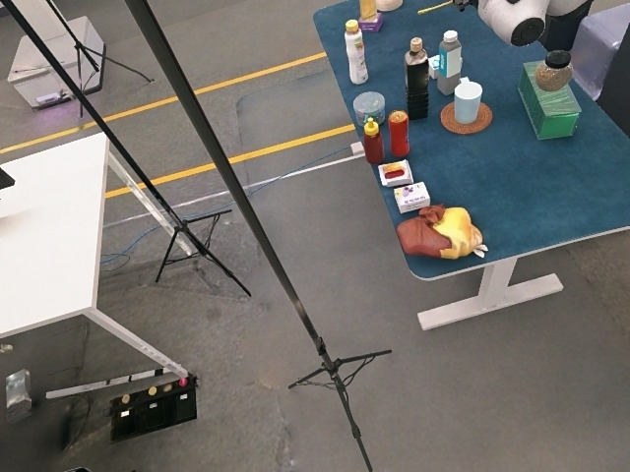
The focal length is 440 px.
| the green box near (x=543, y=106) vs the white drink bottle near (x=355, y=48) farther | the white drink bottle |
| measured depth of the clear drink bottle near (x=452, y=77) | 1.42 m |
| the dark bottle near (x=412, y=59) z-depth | 1.26 m |
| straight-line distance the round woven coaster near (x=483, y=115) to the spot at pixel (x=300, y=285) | 1.06 m |
